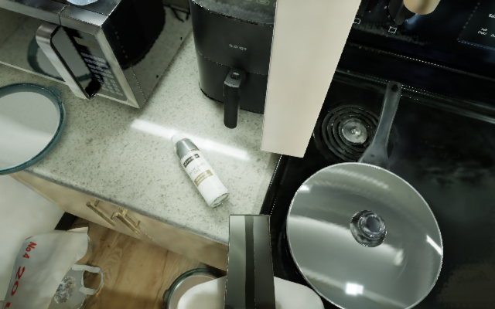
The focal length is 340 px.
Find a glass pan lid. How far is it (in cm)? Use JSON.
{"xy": [395, 264], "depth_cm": 55.5}
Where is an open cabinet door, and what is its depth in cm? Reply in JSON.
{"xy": [302, 61], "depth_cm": 9.7}
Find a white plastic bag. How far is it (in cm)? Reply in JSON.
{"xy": [35, 276], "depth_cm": 122.1}
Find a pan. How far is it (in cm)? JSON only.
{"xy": [374, 153], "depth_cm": 66.7}
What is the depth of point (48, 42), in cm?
64.0
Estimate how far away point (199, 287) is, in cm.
8.7
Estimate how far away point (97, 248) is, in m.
1.55
